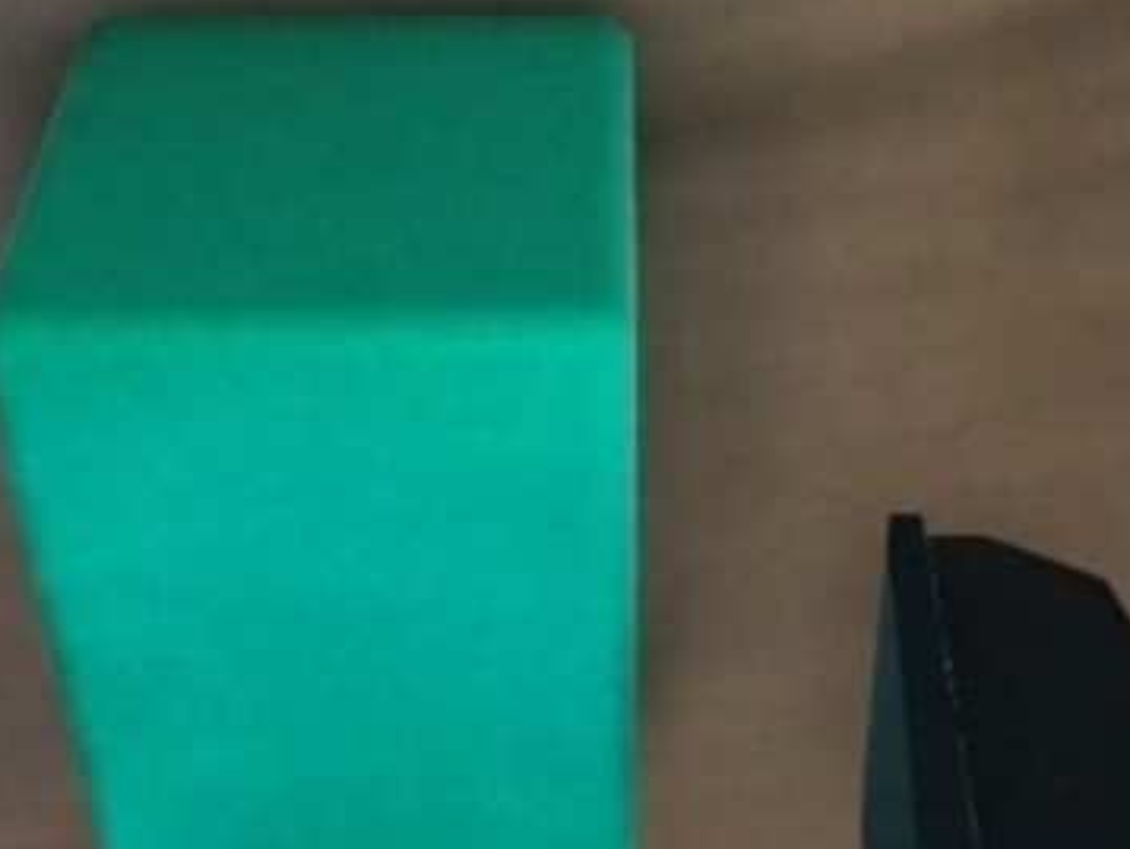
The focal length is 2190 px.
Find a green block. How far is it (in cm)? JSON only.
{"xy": [299, 407], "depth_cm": 10.0}
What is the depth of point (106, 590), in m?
0.108
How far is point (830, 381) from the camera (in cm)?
13.8
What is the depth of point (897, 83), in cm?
12.3
